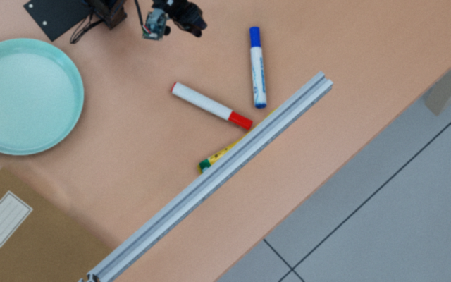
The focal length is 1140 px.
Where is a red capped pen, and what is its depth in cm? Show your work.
Position in the image: (211, 108)
Opposite edges: (172, 86), (229, 115)
Apparent size = sqrt((229 - 172)**2 + (115 - 86)**2) = 64 px
Real size ~ 9.4 cm
Distance = focal length * real size / apparent size = 1140 * 9.4 / 64 = 167.4 cm
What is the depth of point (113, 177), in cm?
165.0
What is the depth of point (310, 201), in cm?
241.2
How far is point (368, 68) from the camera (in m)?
1.724
